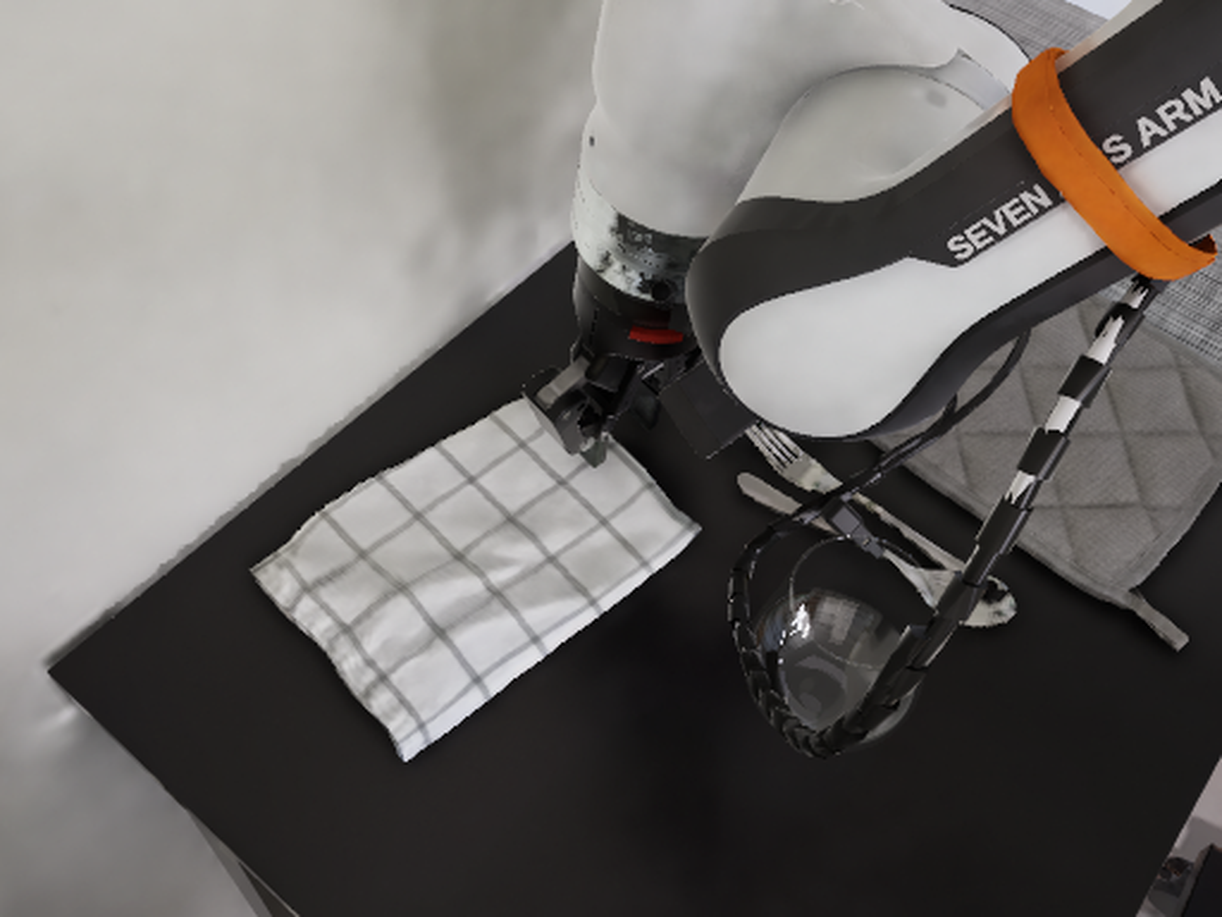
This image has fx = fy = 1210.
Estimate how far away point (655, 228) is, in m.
0.504
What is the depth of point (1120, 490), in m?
0.728
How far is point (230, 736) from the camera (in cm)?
61.6
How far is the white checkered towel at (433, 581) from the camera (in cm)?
70.5
